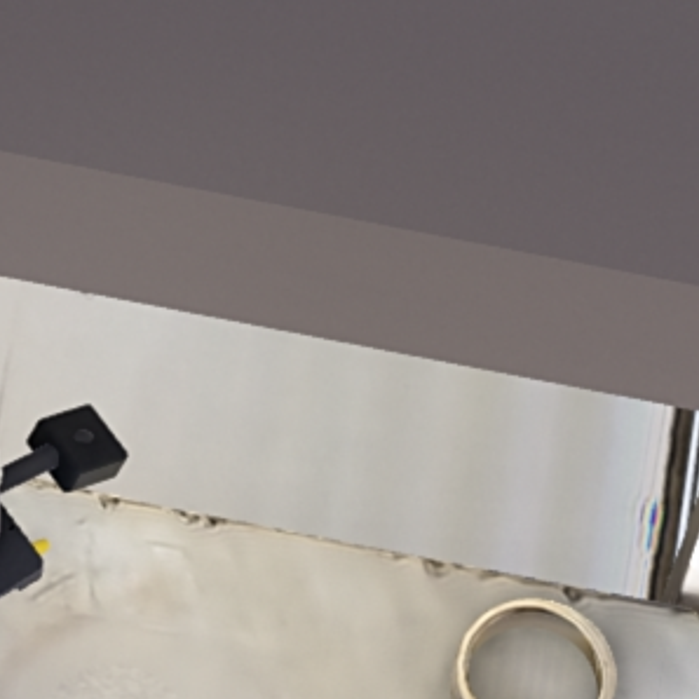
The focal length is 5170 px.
Operator: How far from the camera would you say point (690, 240) is? Give it in mm.
Robot: 1116
Operator: What is the distance between the camera and point (571, 144)? Give it in mm.
Robot: 1124
Operator: How far does the camera sit from point (533, 625)? Give it in mm.
Robot: 3041
Operator: distance camera point (78, 465)
Give it in mm.
Robot: 2902
Operator: Please report the distance between the lens and point (594, 275). Give it in mm.
Robot: 1116
Operator: distance from camera to point (643, 22)? Give it in mm.
Robot: 1139
